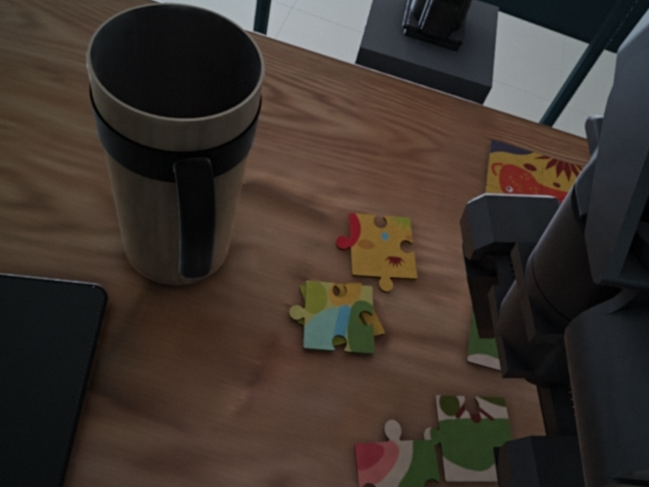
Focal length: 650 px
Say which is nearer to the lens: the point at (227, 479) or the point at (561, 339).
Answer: point at (561, 339)
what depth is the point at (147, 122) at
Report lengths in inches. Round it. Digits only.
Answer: 12
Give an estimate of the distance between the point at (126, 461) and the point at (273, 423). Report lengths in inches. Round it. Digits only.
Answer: 4
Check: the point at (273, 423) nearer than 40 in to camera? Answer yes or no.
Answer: yes
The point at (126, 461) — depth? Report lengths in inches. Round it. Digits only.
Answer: 15
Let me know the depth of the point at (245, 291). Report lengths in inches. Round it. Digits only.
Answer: 18
